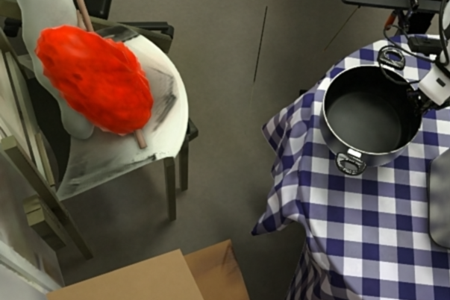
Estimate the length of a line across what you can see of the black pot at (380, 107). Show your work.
Real size ≈ 25.2 cm
Edges: (348, 68), (390, 161)
Size in pixels = √((390 - 348)² + (161 - 68)²) = 102 px
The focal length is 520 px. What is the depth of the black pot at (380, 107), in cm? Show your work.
Depth = focal length · real size / size in pixels = 520 · 25.2 / 102 = 128.5 cm
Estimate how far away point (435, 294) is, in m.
1.20
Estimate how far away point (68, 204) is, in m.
1.94
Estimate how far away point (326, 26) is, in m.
2.54
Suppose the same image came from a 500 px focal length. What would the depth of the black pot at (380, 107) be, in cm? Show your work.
Depth = focal length · real size / size in pixels = 500 · 25.2 / 102 = 123.5 cm
